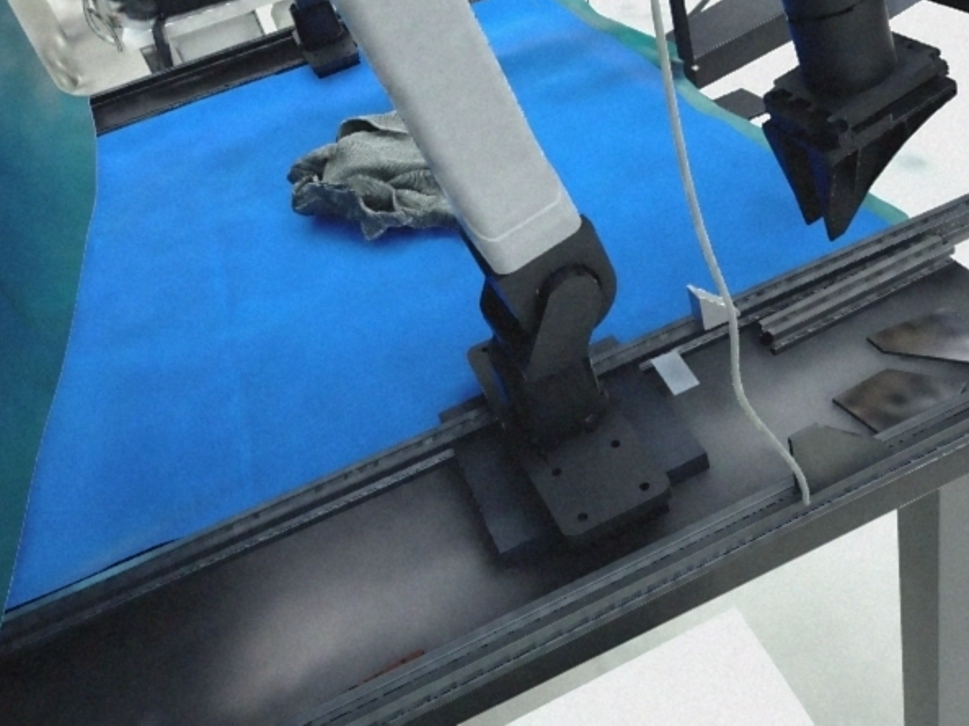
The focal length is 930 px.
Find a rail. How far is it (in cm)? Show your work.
Pixel: (924, 258)
Edge pixels: (760, 342), (953, 245)
Size in the image = √((953 − 760)² + (342 − 245)²) = 216 px
Real size ≈ 16.2 cm
Depth = focal length × real size ÷ size in the image = 930 × 16.2 ÷ 216 = 69.8 cm
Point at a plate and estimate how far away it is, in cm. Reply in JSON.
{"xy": [942, 323], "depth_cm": 64.1}
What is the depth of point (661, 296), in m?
0.732
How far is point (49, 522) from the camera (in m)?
0.663
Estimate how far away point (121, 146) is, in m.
1.244
